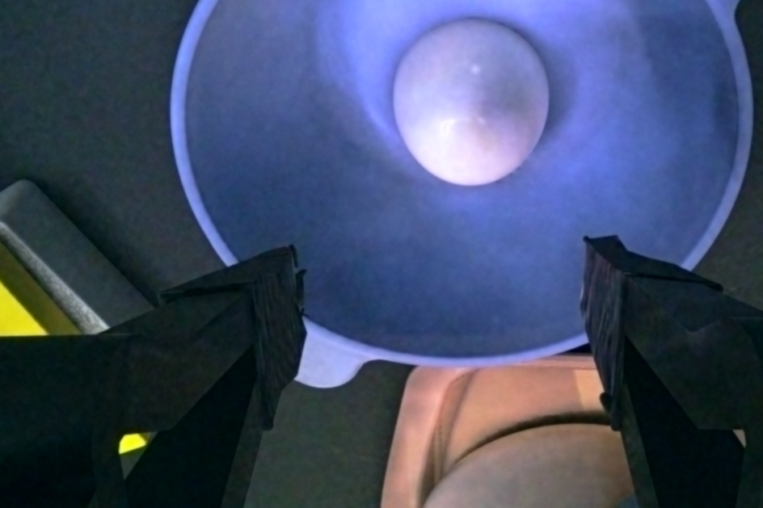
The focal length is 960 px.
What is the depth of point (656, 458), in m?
0.14
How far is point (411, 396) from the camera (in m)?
0.29
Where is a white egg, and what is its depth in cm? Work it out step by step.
Location: (481, 132)
Edge pixels: (470, 19), (470, 185)
Size in the image = 185 - 19 = 166 px
Physical size: about 4.1 cm
Distance = focal length * physical size / size in the image = 960 * 4.1 / 166 = 23.7 cm
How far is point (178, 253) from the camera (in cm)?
28.1
